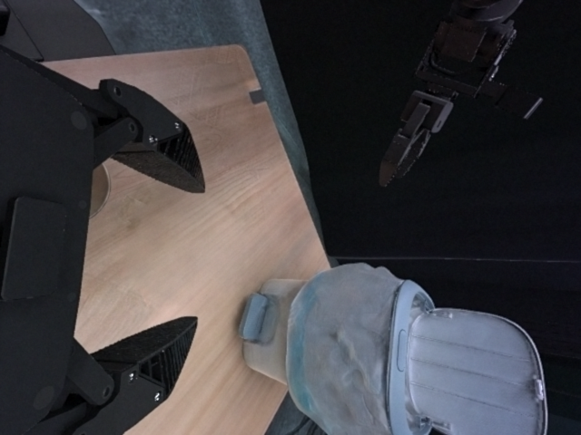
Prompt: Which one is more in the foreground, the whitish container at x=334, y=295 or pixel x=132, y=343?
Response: Pixel x=132, y=343 is nearer the lens.

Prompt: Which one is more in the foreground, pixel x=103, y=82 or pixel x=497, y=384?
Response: Pixel x=103, y=82 is nearer the lens.

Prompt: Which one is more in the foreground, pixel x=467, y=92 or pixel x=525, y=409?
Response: Pixel x=525, y=409 is nearer the lens.

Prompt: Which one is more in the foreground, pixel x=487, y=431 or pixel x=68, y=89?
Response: Pixel x=68, y=89 is nearer the lens.

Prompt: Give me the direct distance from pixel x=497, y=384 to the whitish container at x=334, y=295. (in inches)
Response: Somewhere around 9.7 in.

